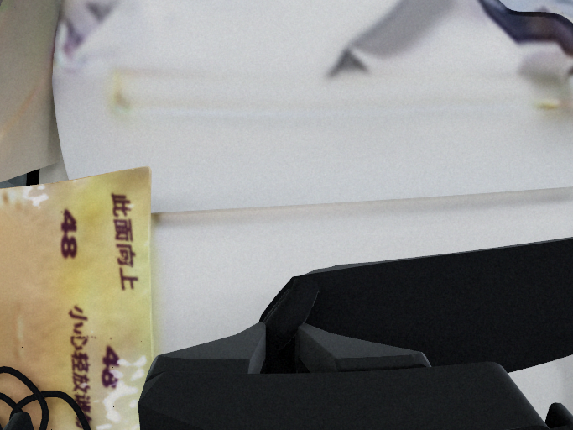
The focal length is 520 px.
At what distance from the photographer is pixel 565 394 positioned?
367 mm

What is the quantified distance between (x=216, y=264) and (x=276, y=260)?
0.043m

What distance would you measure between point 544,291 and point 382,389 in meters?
0.123

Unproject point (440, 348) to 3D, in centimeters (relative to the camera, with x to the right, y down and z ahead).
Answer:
(5.7, 5.0, 18.4)

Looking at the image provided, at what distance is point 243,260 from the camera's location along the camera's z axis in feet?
1.216

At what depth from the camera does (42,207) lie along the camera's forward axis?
361mm

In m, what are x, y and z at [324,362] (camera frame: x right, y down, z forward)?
(0.008, 0.032, 0.111)

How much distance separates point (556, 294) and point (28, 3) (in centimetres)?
49.4

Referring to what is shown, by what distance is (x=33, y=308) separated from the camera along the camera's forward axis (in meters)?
0.348

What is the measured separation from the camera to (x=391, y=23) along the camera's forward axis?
1.702 feet

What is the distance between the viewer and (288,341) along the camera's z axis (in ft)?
0.527

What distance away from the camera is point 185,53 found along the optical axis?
0.506 meters

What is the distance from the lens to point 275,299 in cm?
17.2

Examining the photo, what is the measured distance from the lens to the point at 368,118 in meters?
0.489

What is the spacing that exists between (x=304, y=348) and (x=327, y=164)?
0.349 metres

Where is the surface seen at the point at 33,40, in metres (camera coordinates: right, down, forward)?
(-0.253, -0.170, 0.457)

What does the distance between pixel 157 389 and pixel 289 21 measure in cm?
48.2
